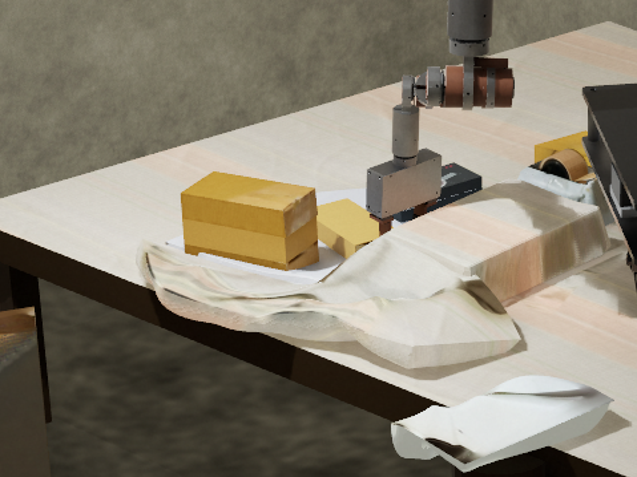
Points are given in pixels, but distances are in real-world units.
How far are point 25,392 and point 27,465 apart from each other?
0.150 meters

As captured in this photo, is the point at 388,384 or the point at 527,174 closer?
the point at 388,384

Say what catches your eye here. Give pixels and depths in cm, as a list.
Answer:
- tall brown box [7,392]: 452.4 cm

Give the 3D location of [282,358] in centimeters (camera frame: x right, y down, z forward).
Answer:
(-6.2, 20.5, 428.6)

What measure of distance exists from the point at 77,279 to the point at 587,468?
1199mm

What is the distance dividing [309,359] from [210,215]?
1.284 ft

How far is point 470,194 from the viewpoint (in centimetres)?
477.9

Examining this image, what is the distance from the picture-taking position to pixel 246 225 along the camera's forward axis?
445.1 cm

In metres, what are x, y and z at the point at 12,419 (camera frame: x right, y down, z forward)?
(-0.557, 0.329, 4.547)

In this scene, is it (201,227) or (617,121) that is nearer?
(617,121)

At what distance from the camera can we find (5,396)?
14.852 feet

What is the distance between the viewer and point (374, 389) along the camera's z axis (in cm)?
414.2

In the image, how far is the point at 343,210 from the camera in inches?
184.00

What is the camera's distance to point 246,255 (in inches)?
176.28

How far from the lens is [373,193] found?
14.665 feet

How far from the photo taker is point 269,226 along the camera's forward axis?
442.6 cm

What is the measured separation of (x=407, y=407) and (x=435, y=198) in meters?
0.578

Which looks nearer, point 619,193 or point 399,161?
point 619,193
